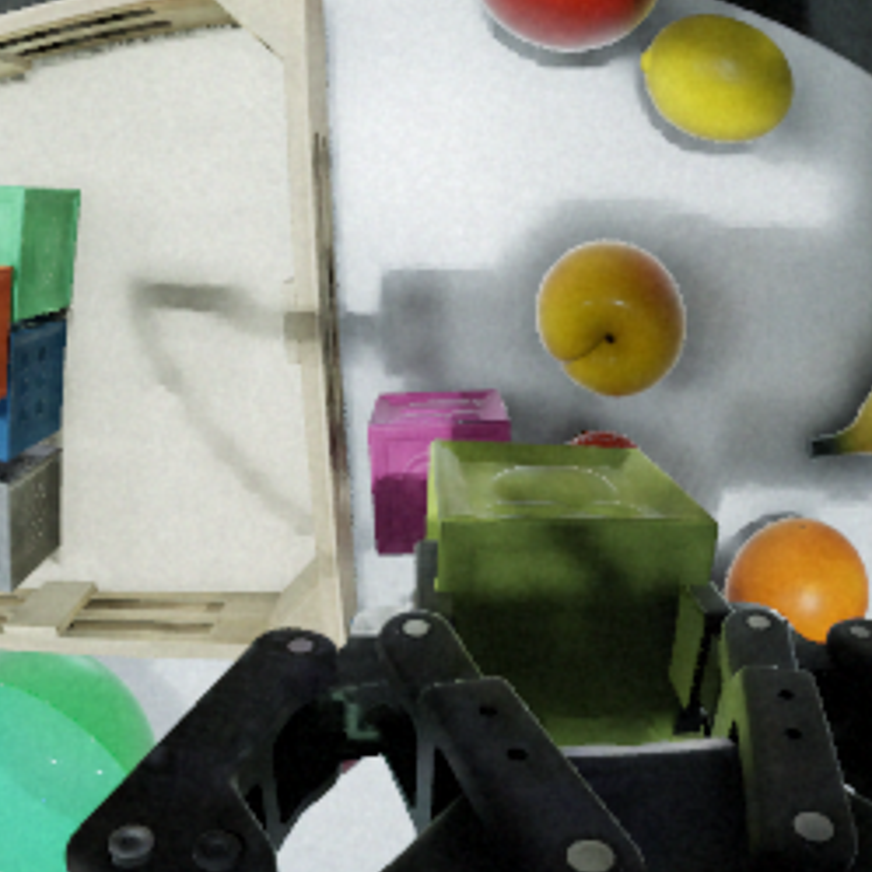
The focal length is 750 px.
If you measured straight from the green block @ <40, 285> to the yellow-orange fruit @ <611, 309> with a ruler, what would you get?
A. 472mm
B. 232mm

B. 232mm

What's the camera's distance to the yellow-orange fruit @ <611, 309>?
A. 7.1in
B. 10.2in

B. 10.2in

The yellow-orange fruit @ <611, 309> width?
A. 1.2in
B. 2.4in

B. 2.4in

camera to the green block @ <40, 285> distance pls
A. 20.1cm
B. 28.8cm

B. 28.8cm

